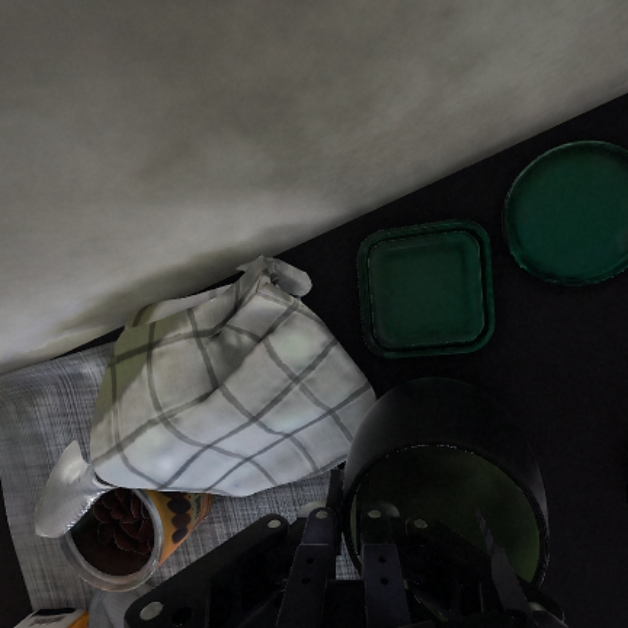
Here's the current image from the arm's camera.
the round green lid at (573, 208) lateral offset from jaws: Right by 0.14 m
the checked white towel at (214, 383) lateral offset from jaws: Left by 0.09 m
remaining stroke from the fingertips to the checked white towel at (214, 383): 0.04 m
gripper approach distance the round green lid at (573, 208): 0.05 m
